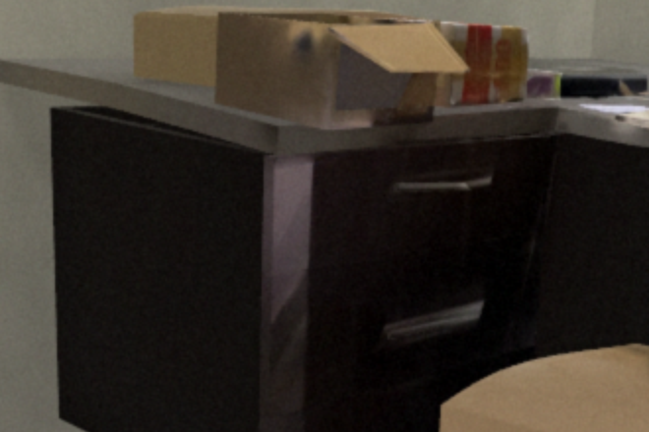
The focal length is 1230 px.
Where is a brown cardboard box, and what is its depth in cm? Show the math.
Location: (311, 73)
Edges: (216, 68), (444, 74)
Size in pixels = √((444 - 216)² + (74 - 68)²) = 228 px
True size ≈ 26.2 cm
Distance = focal length × true size / size in pixels = 1230 × 26.2 / 228 = 141.3 cm
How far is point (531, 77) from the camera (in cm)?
166.4
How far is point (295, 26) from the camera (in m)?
1.329
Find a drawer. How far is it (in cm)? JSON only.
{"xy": [465, 191], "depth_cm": 157.9}
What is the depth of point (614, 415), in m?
1.374
